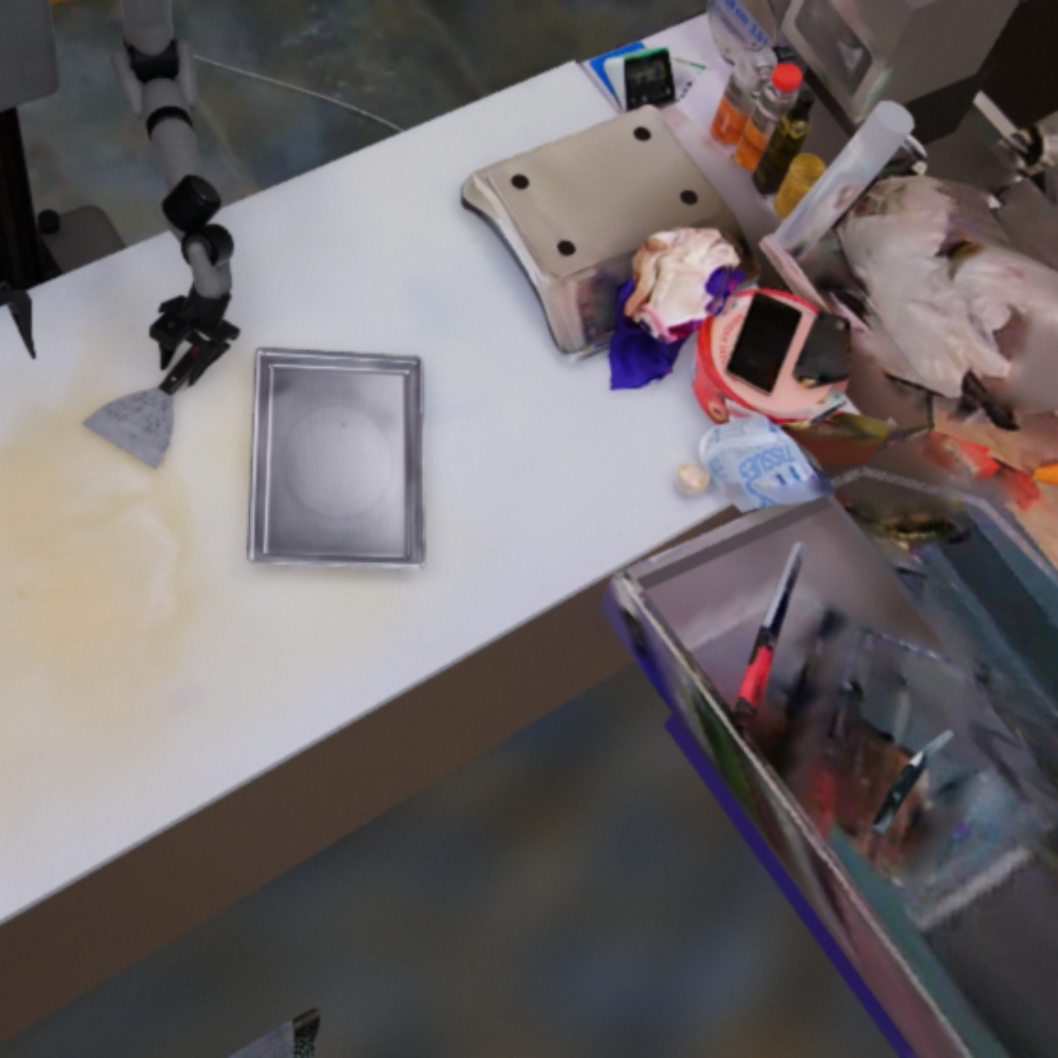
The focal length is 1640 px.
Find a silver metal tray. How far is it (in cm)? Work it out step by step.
Pixel: (337, 412)
Edges: (250, 455), (423, 461)
Apparent span = √((423 − 250)² + (461 − 455)²) = 173 px
Real span ≈ 24.2 cm
Depth = focal length × real span / apparent span = 1640 × 24.2 / 173 = 229.4 cm
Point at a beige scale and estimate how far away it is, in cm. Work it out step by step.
Pixel: (561, 202)
Edges: (519, 269), (711, 184)
Apparent span = √((711 − 519)² + (269 − 184)²) = 210 px
Real span ≈ 33.9 cm
Depth = focal length × real span / apparent span = 1640 × 33.9 / 210 = 264.7 cm
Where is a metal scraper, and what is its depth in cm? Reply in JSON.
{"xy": [133, 414], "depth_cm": 232.2}
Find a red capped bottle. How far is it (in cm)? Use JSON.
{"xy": [744, 154], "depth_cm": 269.8}
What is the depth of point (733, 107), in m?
2.665
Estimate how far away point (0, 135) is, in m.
2.630
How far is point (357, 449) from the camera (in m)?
2.345
